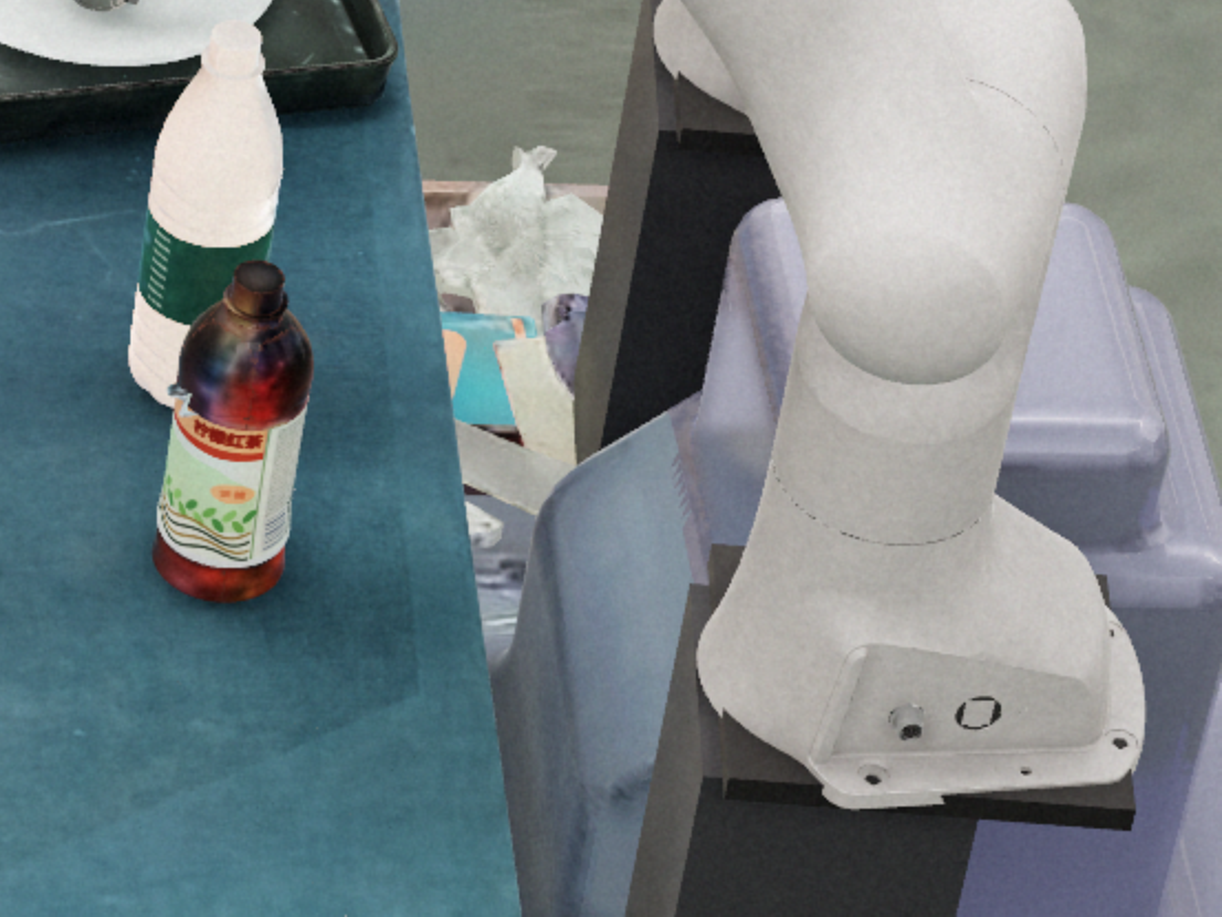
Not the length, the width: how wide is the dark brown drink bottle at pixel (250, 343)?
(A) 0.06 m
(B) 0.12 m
(A) 0.06 m
